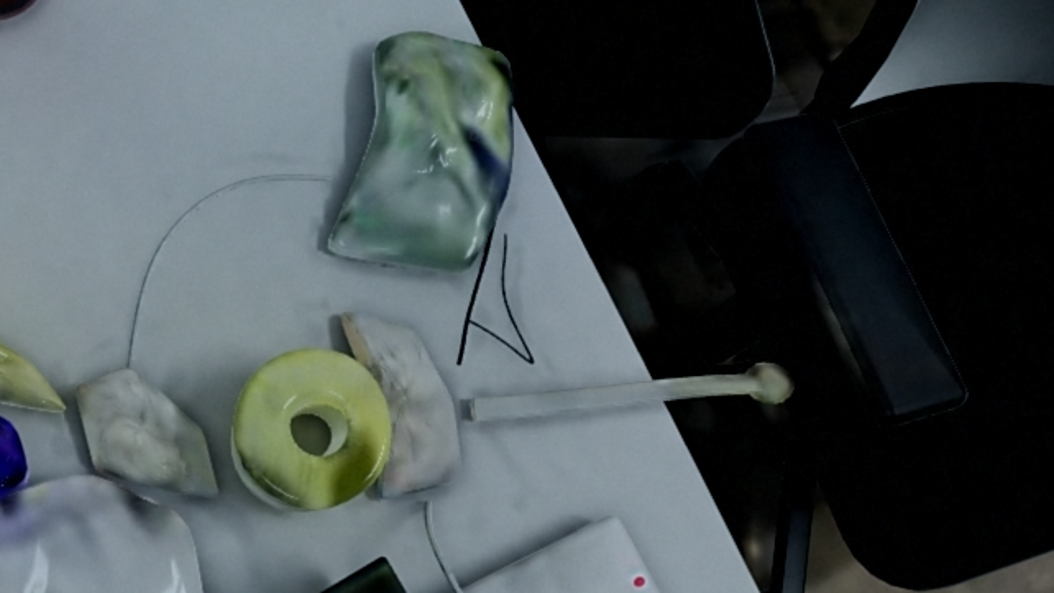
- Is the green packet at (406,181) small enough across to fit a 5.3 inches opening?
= yes
